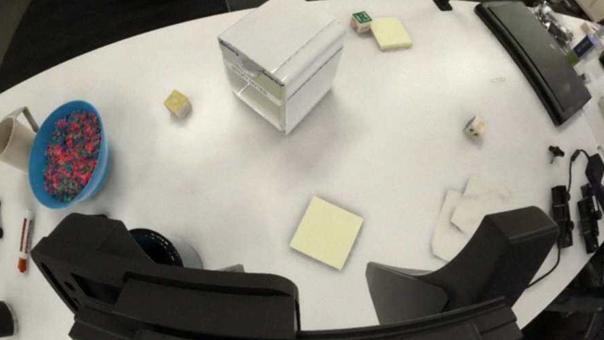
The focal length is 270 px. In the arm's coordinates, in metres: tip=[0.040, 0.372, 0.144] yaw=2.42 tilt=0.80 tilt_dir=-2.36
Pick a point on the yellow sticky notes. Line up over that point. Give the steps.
Yellow sticky notes: pixel (322, 230)
Where the gripper would land: (293, 258)
Offset right in the picture ≈ 0.039 m
Offset up in the picture ≈ 0.038 m
Picture right, in the arm's axes = (cos(yaw), sin(yaw)) = (cos(2.42), sin(2.42)) = (-0.751, 0.661)
Picture up, in the arm's axes = (-sin(yaw), cos(yaw)) = (-0.661, -0.751)
Move = offset right · picture right + offset up · picture up = 0.039 · (-0.751, 0.661) + 0.038 · (-0.661, -0.751) = (-0.054, -0.003) m
Goal = tip + move = (0.040, 0.372) + (-0.054, -0.003) = (-0.014, 0.369) m
Distance to move = √((-0.054)² + (-0.003)²) = 0.054 m
Lined up to begin with (within 0.02 m)? 0.054 ≥ 0.02, so no
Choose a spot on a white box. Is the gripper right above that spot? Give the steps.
White box: pixel (280, 49)
Where the gripper would land: (293, 258)
Offset right in the picture ≈ -0.020 m
Offset up in the picture ≈ 0.225 m
Picture right, in the arm's axes = (cos(yaw), sin(yaw)) = (cos(2.42), sin(2.42)) = (-0.751, 0.661)
Picture up, in the arm's axes = (-sin(yaw), cos(yaw)) = (-0.661, -0.751)
Move = offset right · picture right + offset up · picture up = -0.020 · (-0.751, 0.661) + 0.225 · (-0.661, -0.751) = (-0.134, -0.182) m
Goal = tip + move = (0.040, 0.372) + (-0.134, -0.182) = (-0.094, 0.190) m
Distance to move = √((-0.134)² + (-0.182)²) = 0.226 m
Lined up (within 0.02 m)? 0.226 ≥ 0.02, so no
